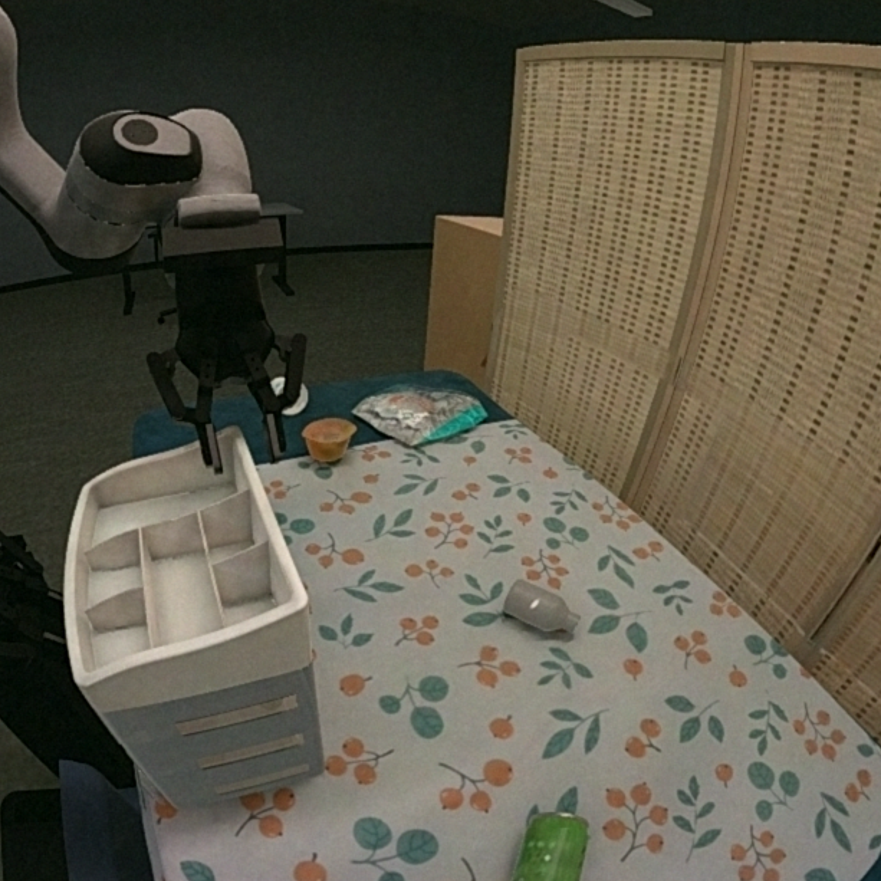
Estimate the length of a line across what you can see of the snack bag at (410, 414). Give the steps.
Real size ~ 22.4 cm
Endpoints: (357, 406), (475, 424)
Size in pixels = sqrt((475 - 357)**2 + (424 - 406)**2) = 119 px
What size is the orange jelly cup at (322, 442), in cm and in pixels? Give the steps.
Real size ~ 7.6 cm
Endpoints: (315, 458), (335, 418)
Size in pixels = sqrt((335 - 315)**2 + (458 - 418)**2) = 45 px
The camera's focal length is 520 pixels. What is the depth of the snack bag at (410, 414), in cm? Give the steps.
Distance = focal length * real size / size in pixels = 520 * 22.4 / 119 = 97.9 cm
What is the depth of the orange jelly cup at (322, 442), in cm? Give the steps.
Distance = focal length * real size / size in pixels = 520 * 7.6 / 45 = 87.8 cm
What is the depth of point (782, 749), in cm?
36.7
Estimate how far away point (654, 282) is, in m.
0.85
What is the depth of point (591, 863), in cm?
30.6
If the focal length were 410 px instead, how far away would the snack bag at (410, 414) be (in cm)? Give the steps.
Distance = focal length * real size / size in pixels = 410 * 22.4 / 119 = 77.2 cm
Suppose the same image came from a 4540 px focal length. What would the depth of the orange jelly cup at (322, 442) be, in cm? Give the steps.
Distance = focal length * real size / size in pixels = 4540 * 7.6 / 45 = 766.8 cm
